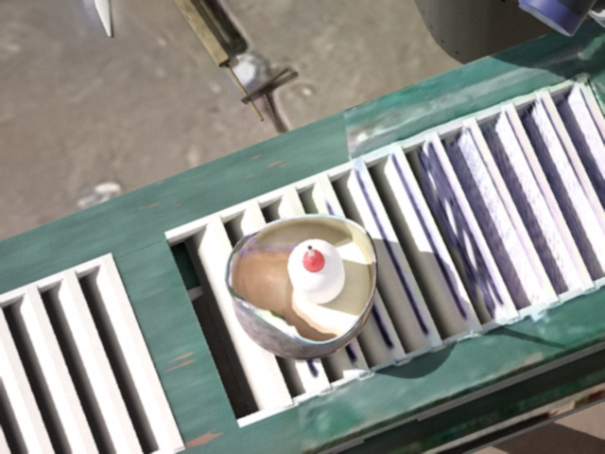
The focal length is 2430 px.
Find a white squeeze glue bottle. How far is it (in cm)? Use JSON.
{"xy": [313, 289], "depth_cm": 244.5}
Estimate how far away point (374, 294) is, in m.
2.533
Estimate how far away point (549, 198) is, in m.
2.553
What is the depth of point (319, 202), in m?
2.564
